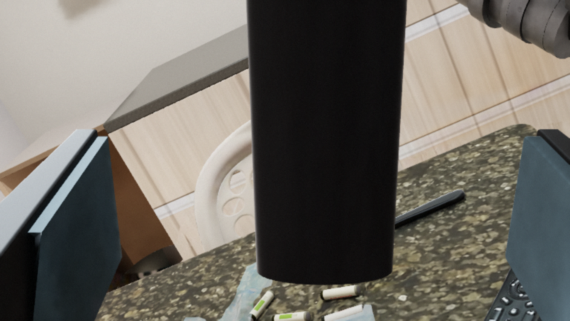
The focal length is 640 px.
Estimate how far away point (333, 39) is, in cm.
14.8
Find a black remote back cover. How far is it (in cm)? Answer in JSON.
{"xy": [337, 102], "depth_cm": 15.4}
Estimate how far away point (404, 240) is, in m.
0.711
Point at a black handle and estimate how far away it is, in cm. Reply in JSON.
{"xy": [444, 202], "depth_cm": 72.7}
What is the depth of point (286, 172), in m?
0.163
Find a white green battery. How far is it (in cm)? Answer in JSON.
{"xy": [261, 305], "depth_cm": 70.8}
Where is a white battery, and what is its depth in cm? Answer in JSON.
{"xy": [332, 294], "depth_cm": 66.5}
